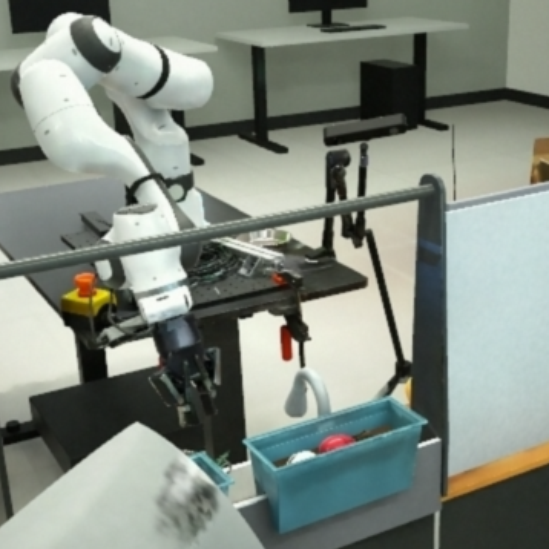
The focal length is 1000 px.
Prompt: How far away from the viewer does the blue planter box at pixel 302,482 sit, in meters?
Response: 1.41m.

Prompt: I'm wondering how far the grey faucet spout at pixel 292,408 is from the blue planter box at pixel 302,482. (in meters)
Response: 0.22m.

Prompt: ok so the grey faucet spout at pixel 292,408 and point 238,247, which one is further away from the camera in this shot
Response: Point 238,247.

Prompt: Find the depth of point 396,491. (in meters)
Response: 1.52m.

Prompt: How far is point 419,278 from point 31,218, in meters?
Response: 1.38m.

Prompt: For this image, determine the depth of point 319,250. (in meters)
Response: 2.21m.

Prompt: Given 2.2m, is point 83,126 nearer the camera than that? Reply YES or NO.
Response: YES.

